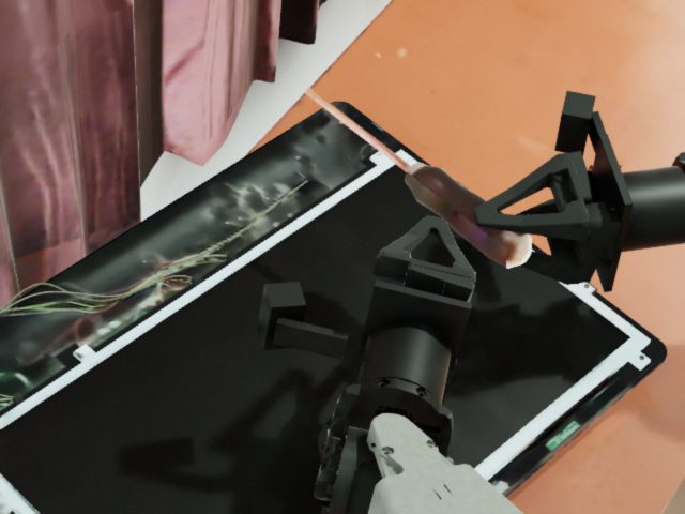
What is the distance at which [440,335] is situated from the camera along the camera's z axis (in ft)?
3.744

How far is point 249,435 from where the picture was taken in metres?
1.247

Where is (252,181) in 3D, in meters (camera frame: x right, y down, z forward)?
(-0.075, -0.063, 1.426)

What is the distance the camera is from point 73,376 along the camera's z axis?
4.151 feet

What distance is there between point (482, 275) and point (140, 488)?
33.5 centimetres

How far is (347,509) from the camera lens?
1.048m

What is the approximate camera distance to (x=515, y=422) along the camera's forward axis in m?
1.279

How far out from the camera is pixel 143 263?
1356 mm

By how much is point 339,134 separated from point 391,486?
0.533m

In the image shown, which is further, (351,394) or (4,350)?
(4,350)

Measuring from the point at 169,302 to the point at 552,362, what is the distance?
0.982 ft

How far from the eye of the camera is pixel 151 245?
136.9 centimetres

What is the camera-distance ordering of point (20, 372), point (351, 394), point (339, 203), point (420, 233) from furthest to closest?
point (339, 203) → point (20, 372) → point (420, 233) → point (351, 394)

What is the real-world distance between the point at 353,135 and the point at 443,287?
1.170 feet

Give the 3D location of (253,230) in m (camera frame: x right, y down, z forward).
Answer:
(-0.072, -0.021, 1.390)

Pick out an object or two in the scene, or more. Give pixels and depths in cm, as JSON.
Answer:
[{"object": "screwdriver", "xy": [501, 251], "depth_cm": 121.5}]

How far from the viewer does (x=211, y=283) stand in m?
1.337

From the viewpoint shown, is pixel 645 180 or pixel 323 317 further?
pixel 323 317
